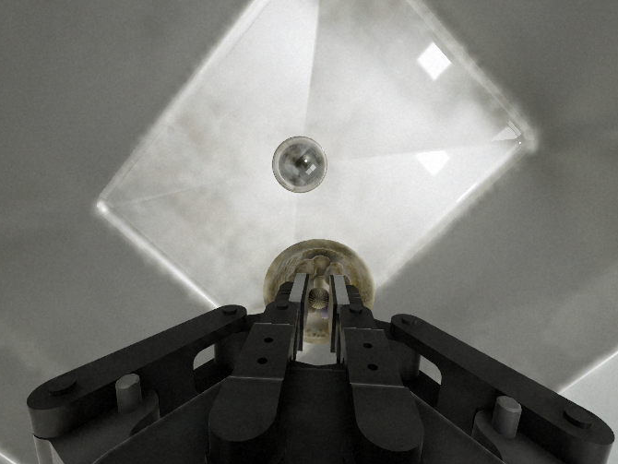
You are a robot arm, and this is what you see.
**How much distance separates the camera from the spot at pixel (557, 453)?**
0.061 meters

**Give me the direct distance from the spot at pixel (97, 133) to the spot at pixel (557, 453).**
0.419 meters

**quick q: the spot at pixel (597, 232) under 0.089 meters from the cam?**
No

**Determine the distance from the spot at pixel (597, 232) to the spot at pixel (430, 253).**
0.181 meters

**Distance of the spot at pixel (302, 243) relative to the spot at pixel (540, 189)?**
0.287 meters

